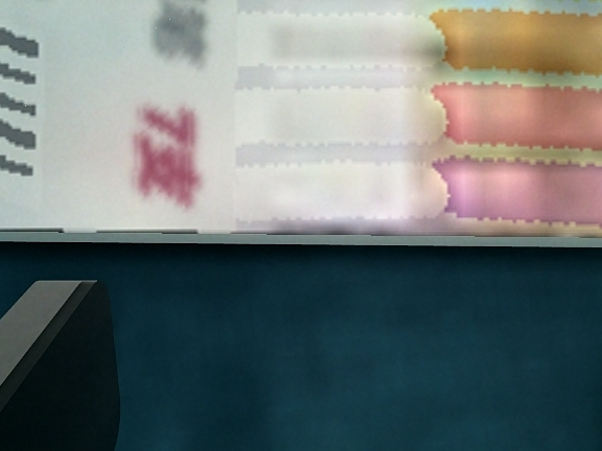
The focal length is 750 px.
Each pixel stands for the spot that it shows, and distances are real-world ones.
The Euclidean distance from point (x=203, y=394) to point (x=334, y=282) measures 3.2cm.
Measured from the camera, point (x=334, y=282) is 14.0cm away.
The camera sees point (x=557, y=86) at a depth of 12.5cm.
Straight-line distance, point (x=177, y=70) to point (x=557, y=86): 6.4cm.
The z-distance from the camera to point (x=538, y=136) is 12.5cm.
